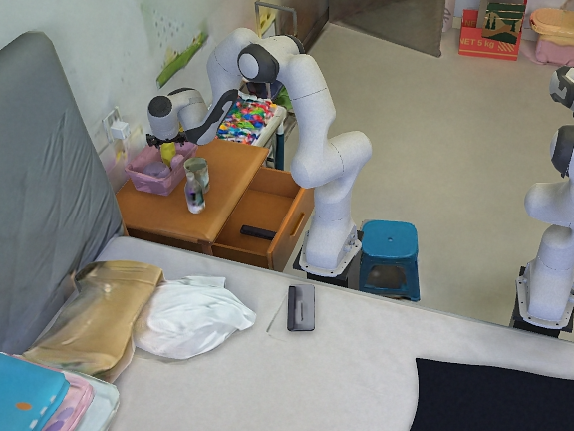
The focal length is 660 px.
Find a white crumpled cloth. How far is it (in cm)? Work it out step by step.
Location: (167, 326)
Opposite edges: (137, 347), (228, 290)
Apparent size = sqrt((228 - 137)^2 + (347 - 290)^2) = 107 px
Actual size ≈ 28.0 cm
Depth = focal length * actual size / apparent size = 660 * 28.0 / 107 = 172.7 cm
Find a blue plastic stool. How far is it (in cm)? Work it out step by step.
Location: (401, 250)
Opposite edges: (389, 294), (390, 221)
Apparent size = sqrt((390 - 389)^2 + (294 - 221)^2) = 73 px
Actual size ≈ 28.5 cm
Depth = focal length * actual size / apparent size = 660 * 28.5 / 73 = 257.7 cm
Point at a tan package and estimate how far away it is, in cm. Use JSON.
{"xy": [82, 336], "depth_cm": 171.0}
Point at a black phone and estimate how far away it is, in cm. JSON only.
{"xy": [299, 293], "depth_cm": 194.4}
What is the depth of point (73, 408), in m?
1.484
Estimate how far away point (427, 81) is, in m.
3.783
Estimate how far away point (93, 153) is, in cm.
195.0
